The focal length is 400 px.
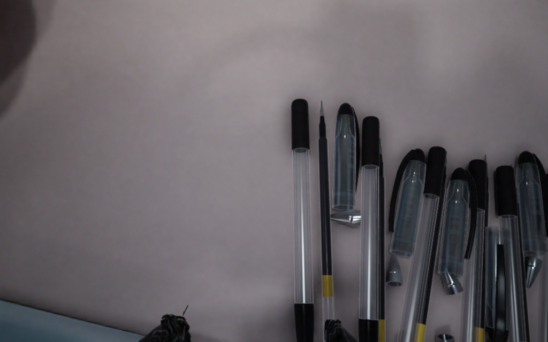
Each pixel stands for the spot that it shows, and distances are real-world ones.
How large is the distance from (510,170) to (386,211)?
0.245 ft

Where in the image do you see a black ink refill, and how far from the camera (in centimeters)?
[326,222], 20.4 centimeters

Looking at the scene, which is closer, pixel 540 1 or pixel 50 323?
pixel 50 323

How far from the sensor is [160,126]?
8.32 inches

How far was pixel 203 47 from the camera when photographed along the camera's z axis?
0.751 feet

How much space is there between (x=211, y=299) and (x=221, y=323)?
0.039ft

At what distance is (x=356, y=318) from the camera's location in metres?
0.198

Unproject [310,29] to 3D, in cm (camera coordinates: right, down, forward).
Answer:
(2.2, -8.6, 24.4)

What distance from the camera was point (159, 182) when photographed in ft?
0.665

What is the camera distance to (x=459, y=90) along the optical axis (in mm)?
248

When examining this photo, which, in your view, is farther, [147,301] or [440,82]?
[440,82]

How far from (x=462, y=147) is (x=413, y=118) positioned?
3.3 cm

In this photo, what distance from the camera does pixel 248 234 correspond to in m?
0.202

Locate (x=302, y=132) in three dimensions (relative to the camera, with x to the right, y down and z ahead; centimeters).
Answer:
(1.5, -2.0, 21.2)

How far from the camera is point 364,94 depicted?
236 mm

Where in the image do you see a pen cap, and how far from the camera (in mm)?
(404, 230), 202 mm

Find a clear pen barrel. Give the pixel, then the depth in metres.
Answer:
(299, 148), 0.209 metres

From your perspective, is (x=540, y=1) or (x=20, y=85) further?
(x=540, y=1)

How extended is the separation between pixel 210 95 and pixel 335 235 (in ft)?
0.332

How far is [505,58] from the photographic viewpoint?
0.855 feet
